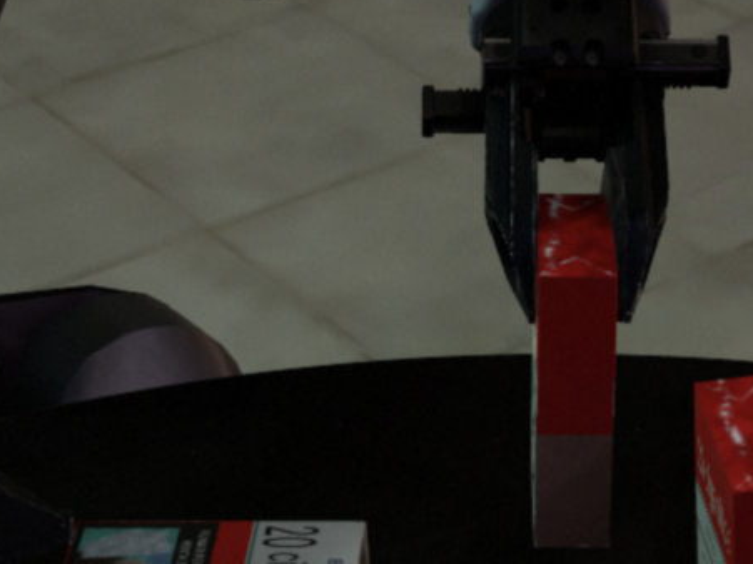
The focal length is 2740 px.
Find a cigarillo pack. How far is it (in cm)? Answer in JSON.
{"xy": [580, 519], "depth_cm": 81.3}
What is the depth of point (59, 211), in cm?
252.0
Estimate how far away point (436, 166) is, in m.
2.579
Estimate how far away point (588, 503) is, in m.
0.811
